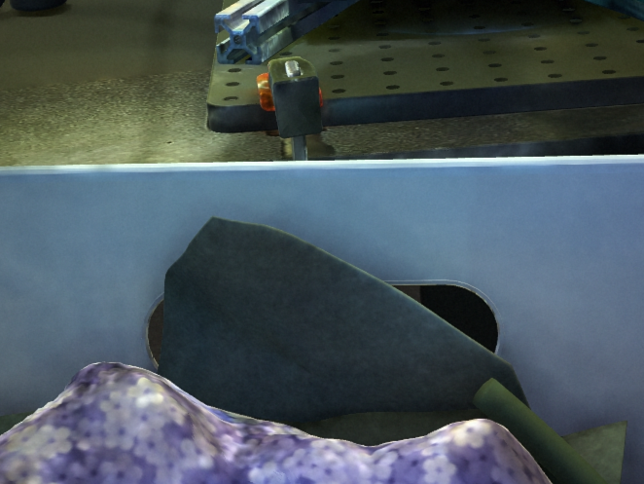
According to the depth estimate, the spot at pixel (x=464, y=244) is 47.3 cm from the camera.
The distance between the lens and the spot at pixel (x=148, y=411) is 41.1 cm.
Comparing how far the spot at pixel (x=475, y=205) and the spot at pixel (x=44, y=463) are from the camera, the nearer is the spot at pixel (x=44, y=463).
